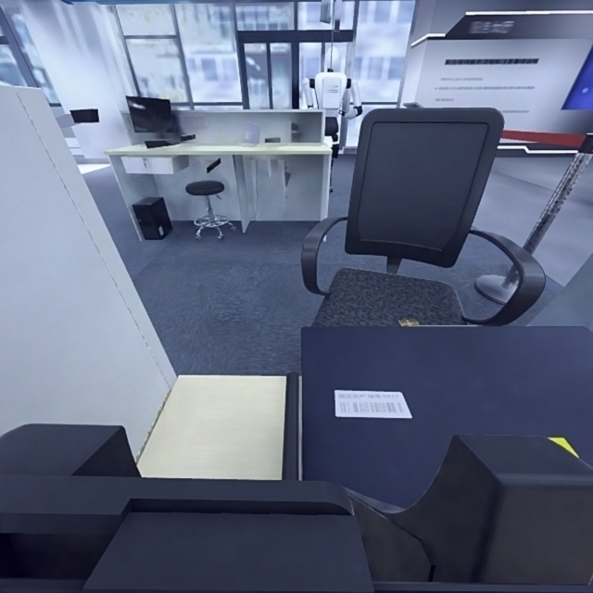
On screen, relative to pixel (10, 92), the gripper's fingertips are lower.
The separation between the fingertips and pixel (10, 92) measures 24.2 cm.
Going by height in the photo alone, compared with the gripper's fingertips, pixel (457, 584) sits lower.
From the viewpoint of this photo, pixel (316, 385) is 24.6 cm away.
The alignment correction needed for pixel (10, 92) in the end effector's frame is 13.3 cm to the left and 20.0 cm up.
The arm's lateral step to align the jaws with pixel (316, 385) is 2.7 cm to the right.
